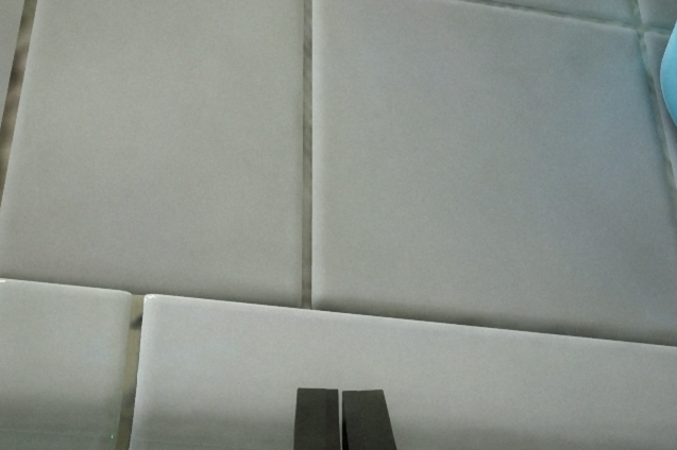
How far are the pincers' tips from the point at [137, 414], in cm? Tell me briefly.

My estimate: 7.2 cm.

Tell me the along-axis distance from the gripper's tips to the point at [593, 218]. Give it in cm. Tell me briefly.

About 12.0 cm along the axis.

Tell me whether the hand should shift up or down, as the wrist camera sees it, to point at the point at [593, 218]. Tell me briefly.

In the picture, up.

How should I move, left or right, to get my gripper in line with the point at [593, 218]? Tell me briefly.

It's right for the point at [593, 218].

